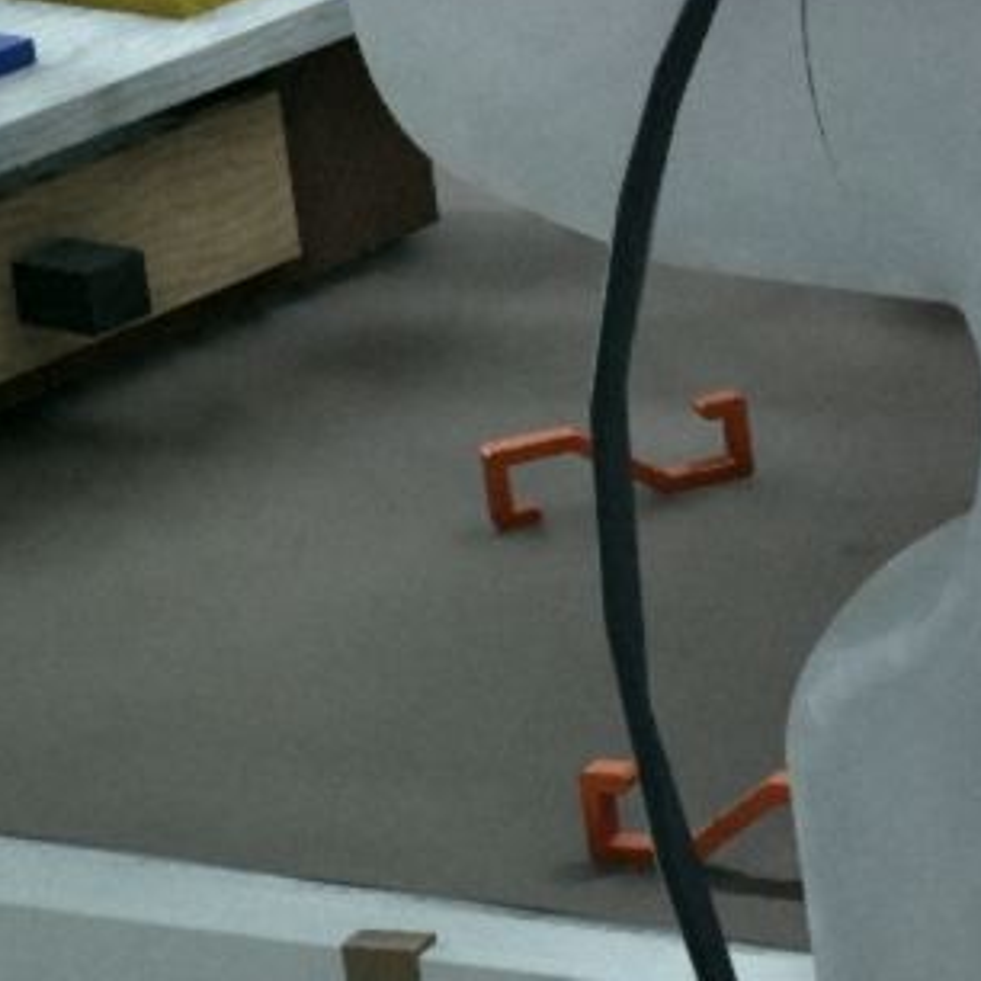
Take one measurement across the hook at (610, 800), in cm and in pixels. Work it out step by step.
True size: about 2.2 cm
Edges: (602, 760), (623, 864)
Size in the image = sqrt((623 - 602)^2 + (864 - 760)^2) = 106 px
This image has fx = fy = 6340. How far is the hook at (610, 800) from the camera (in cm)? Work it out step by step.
Depth = focal length * true size / size in the image = 6340 * 2.2 / 106 = 131.6 cm
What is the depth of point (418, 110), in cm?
103.8
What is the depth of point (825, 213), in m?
0.976
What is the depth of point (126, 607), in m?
1.497
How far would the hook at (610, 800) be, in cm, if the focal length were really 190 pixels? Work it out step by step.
Depth = focal length * true size / size in the image = 190 * 2.2 / 106 = 3.9 cm
